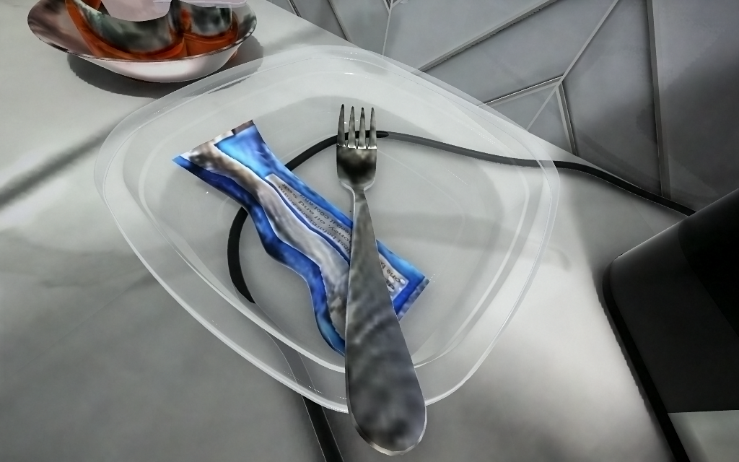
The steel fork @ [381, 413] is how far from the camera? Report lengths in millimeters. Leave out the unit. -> 62
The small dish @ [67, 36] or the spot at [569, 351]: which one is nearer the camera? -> spot at [569, 351]
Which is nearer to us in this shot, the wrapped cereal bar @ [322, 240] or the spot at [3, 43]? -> wrapped cereal bar @ [322, 240]
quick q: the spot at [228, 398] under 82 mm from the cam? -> No.
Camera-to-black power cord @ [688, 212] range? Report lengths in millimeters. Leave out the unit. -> 198
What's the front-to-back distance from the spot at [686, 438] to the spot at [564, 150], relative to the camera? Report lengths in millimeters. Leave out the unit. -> 121
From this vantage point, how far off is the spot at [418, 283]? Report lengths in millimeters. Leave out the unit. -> 133
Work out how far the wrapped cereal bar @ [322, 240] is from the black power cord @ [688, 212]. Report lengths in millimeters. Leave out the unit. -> 252
